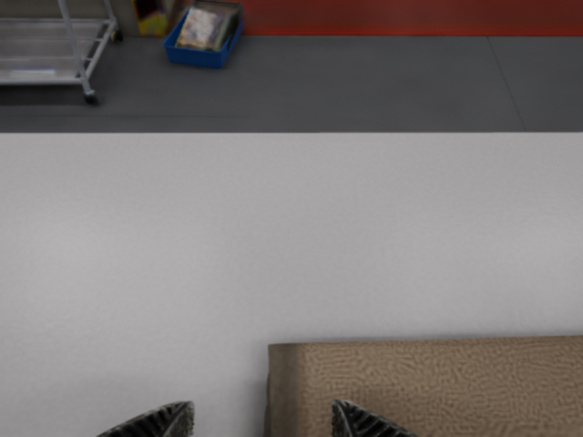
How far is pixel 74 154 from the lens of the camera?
0.922ft

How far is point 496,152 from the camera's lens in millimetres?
282

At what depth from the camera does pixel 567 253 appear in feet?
0.78

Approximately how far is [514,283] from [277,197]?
122 mm

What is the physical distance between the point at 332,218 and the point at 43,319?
0.465 ft

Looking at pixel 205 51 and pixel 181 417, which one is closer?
pixel 181 417

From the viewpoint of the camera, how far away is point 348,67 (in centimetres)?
172.6

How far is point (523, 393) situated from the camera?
0.17 metres

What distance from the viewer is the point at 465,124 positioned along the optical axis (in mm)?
1523

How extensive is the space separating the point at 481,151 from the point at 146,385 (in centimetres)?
21.6

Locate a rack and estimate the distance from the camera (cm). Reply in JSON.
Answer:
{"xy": [26, 47], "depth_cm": 167.6}

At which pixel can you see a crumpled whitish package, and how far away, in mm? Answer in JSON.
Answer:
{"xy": [197, 33], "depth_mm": 1714}

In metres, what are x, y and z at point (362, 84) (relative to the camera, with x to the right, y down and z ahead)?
(0.239, -0.456, 1.663)

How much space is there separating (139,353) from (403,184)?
157 millimetres

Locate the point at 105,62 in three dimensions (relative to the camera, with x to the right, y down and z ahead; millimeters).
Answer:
(-669, -561, 1761)

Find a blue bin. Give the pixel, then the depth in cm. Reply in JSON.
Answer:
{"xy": [217, 58], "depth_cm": 168.4}

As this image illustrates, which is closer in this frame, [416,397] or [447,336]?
[416,397]

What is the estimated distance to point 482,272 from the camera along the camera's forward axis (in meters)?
0.23

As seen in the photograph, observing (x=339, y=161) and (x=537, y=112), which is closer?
(x=339, y=161)

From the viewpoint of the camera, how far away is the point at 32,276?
229mm
